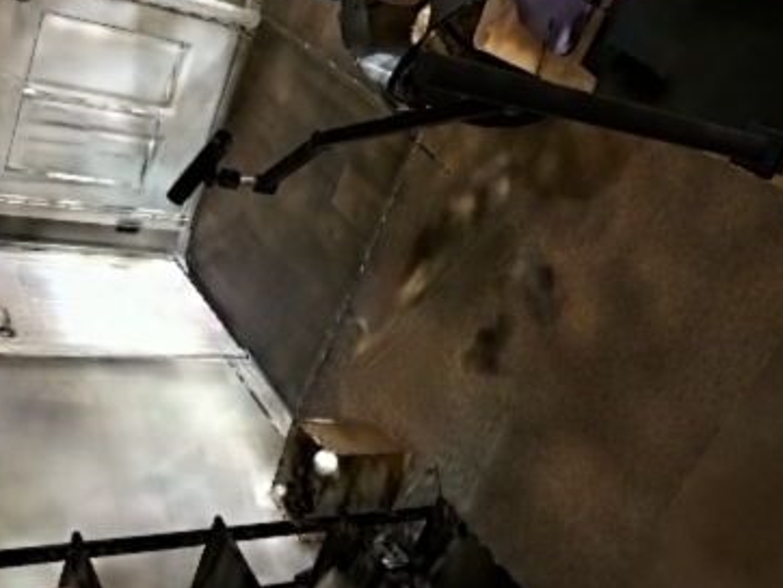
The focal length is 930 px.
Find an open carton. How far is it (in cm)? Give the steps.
Pixel: (370, 472)
Endpoints: (276, 470), (408, 465)
Apparent size = sqrt((408 - 276)**2 + (470 - 465)**2) = 132 px
Real size ~ 41.1 cm
Depth = focal length * real size / apparent size = 930 * 41.1 / 132 = 289.6 cm
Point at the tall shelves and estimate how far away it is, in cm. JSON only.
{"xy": [440, 569], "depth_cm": 264.3}
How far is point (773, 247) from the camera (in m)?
1.958
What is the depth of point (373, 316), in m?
3.075
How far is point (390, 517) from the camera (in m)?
2.545
